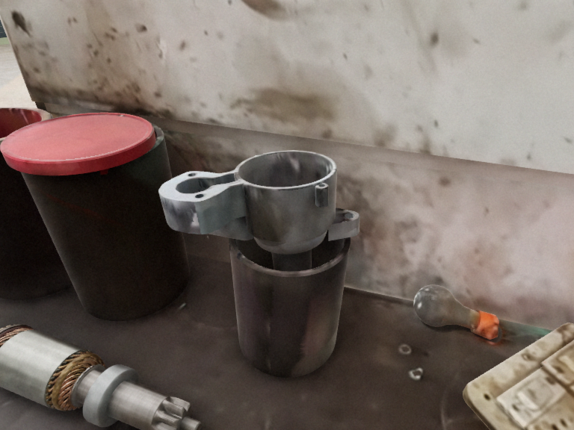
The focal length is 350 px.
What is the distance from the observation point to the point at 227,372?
31.3 cm

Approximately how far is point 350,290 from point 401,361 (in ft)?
0.315

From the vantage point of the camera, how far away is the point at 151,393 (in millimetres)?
263

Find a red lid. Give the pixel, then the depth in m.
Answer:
[78, 133], 0.293 m

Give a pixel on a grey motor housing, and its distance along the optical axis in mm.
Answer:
[274,201], 231 mm

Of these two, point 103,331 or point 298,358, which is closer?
point 298,358

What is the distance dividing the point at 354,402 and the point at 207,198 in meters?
0.209

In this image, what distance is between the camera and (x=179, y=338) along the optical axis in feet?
1.122

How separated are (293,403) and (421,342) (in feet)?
0.459

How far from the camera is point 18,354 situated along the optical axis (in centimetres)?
27.9

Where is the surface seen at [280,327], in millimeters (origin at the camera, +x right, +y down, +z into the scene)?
(-4, 86, 268)

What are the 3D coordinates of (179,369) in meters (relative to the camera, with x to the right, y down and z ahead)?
(-0.094, 0.137, 0.316)

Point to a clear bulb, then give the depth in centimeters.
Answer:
(441, 303), 32.9 centimeters

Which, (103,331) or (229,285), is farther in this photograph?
(229,285)

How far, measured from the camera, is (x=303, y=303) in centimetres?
25.4

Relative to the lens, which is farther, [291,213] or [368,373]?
[368,373]

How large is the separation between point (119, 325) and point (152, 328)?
0.034m

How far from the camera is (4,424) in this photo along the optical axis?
27.9 cm

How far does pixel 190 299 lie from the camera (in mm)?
383

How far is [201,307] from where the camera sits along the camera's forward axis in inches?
14.69
